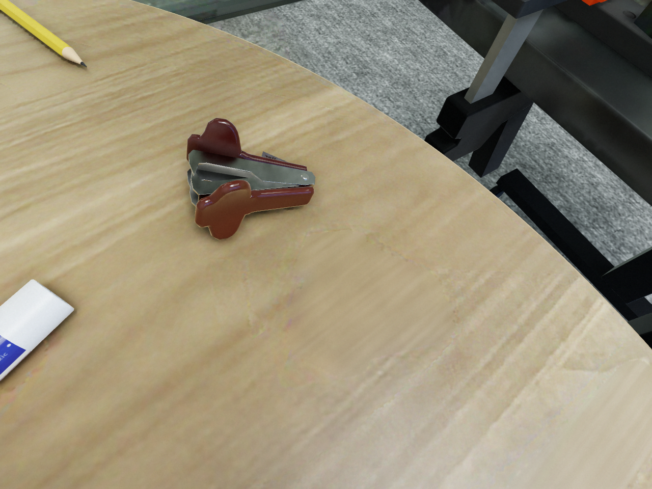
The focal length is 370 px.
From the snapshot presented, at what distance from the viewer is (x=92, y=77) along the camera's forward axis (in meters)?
0.203

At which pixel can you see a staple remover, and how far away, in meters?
[239,191], 0.138 meters

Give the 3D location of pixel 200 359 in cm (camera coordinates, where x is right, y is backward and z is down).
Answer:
(-4.7, -13.9, 4.3)

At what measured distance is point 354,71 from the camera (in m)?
1.345

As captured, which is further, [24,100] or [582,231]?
[582,231]

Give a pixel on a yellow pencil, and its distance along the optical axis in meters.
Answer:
(62, 47), 0.201 meters

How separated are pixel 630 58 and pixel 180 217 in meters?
0.254

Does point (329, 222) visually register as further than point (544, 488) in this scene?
Yes

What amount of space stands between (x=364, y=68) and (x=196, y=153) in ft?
4.484

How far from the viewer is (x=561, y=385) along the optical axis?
0.149m

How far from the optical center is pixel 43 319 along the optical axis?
0.128 meters

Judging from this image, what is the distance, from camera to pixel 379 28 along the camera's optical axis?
4.881ft

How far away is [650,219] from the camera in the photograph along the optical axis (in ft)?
3.779

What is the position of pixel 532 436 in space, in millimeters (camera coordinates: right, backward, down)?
(76, -138, 71)

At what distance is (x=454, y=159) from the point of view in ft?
0.890

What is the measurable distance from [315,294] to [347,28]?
5.151ft

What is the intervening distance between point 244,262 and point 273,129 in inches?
3.10

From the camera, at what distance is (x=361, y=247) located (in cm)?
16.9

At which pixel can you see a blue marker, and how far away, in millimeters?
[19, 329], 124 millimeters

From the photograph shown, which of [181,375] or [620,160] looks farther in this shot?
[620,160]
